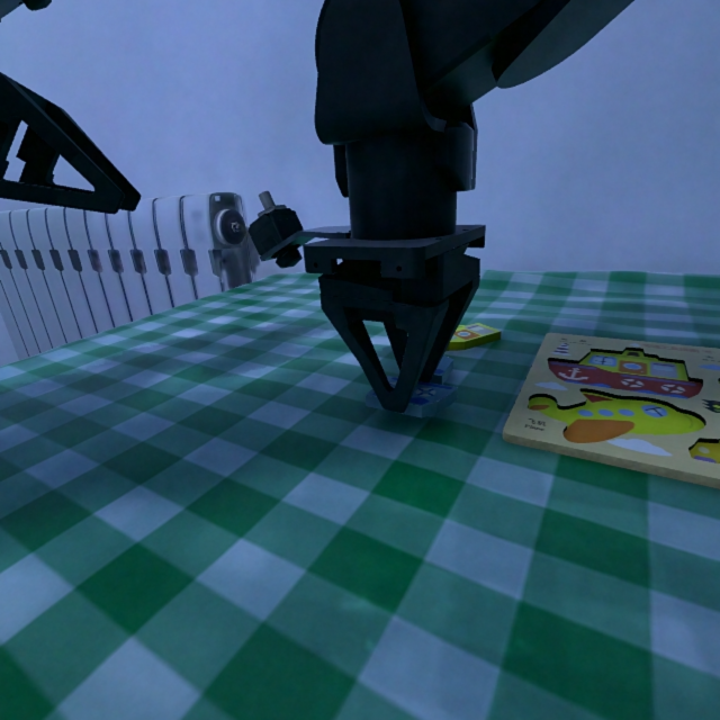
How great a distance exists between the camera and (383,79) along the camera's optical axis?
17.0 centimetres

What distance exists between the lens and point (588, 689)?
4.73 inches

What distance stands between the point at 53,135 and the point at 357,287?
19.6 cm

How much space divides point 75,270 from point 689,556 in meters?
1.165

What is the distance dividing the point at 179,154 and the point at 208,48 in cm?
19.3

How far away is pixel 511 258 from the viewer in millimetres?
613

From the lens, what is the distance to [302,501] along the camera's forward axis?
20.2 cm

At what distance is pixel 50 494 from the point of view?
21.8 cm

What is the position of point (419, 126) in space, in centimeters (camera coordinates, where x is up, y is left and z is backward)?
(9.8, -2.5, -17.4)

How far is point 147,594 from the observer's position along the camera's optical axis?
0.522 ft

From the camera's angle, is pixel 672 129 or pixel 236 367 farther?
pixel 672 129

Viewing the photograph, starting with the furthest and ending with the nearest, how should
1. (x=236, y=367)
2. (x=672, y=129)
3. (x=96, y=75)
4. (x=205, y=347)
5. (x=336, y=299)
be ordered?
(x=96, y=75) → (x=672, y=129) → (x=205, y=347) → (x=236, y=367) → (x=336, y=299)

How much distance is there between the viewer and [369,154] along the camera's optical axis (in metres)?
0.193

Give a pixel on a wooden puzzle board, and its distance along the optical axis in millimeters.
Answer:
(653, 402), 256 millimeters

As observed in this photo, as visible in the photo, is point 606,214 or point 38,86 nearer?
point 606,214

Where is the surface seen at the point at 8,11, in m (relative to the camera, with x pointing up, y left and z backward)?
(0.211, 0.213, -0.253)

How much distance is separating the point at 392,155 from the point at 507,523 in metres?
0.171

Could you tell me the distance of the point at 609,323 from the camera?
39.5 centimetres
